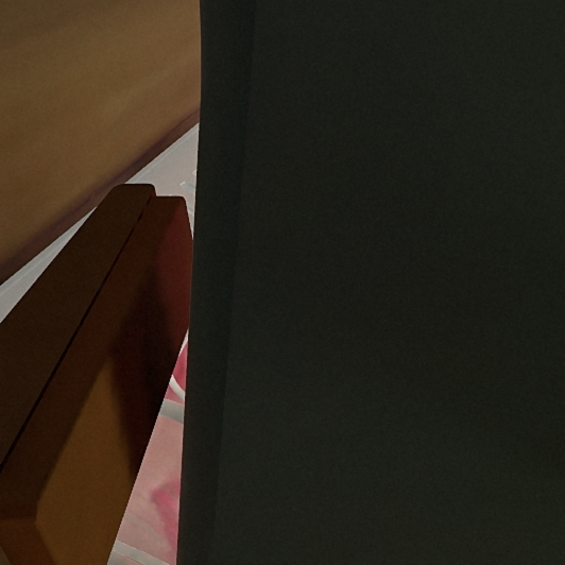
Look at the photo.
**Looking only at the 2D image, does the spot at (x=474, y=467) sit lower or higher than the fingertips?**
lower

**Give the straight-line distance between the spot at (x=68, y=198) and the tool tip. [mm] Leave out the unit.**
125

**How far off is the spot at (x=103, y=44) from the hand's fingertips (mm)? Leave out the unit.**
96

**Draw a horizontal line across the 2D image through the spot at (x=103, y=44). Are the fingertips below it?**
yes

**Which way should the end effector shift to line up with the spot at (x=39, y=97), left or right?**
left

